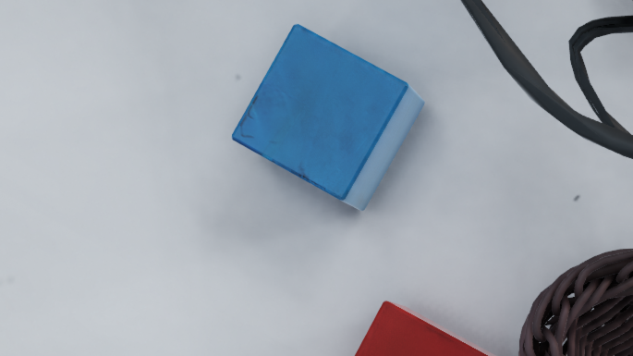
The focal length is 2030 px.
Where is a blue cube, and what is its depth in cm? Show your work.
Location: (329, 141)
Edges: (296, 175), (362, 59)
Span in pixels = sqrt((362 - 296)^2 + (175 - 59)^2) = 133 px
Actual span: about 4.9 cm
Depth = focal length * actual span / span in pixels = 2030 * 4.9 / 133 = 74.8 cm
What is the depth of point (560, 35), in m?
0.78
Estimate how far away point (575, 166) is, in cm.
77.6
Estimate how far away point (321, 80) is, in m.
0.75
